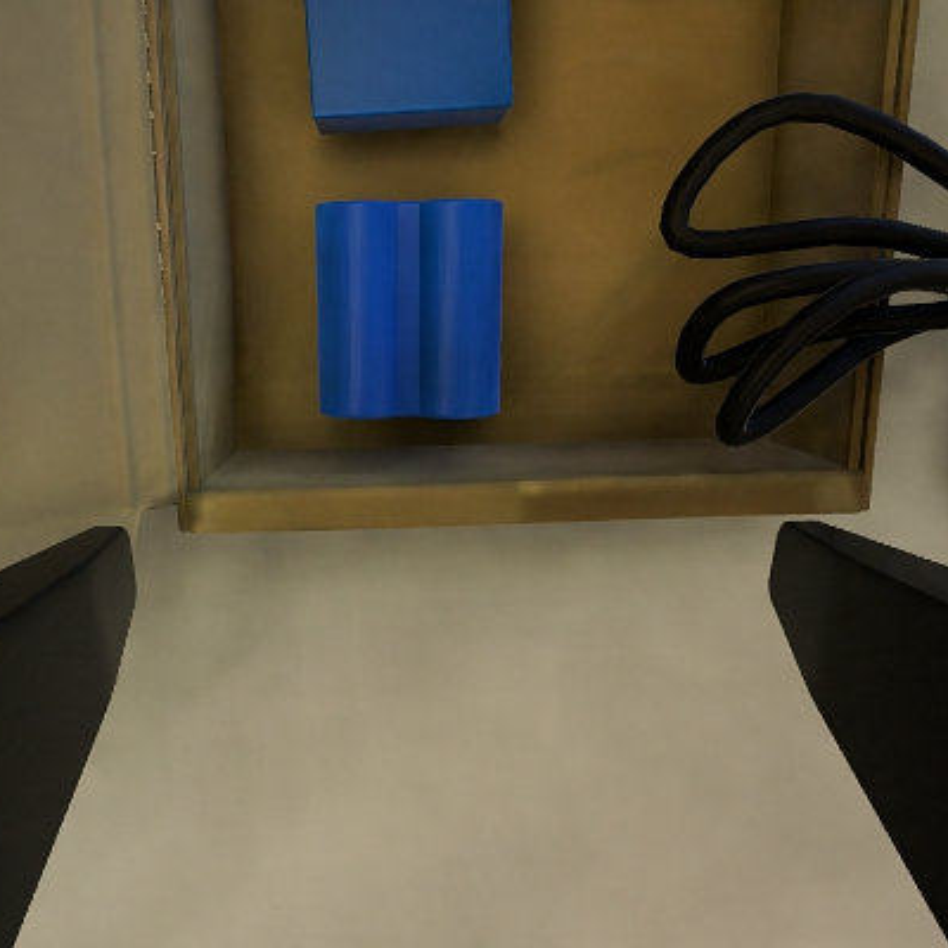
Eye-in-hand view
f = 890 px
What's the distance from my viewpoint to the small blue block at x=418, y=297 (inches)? ~6.3 inches.
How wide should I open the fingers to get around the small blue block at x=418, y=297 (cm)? ~3.4 centimetres.
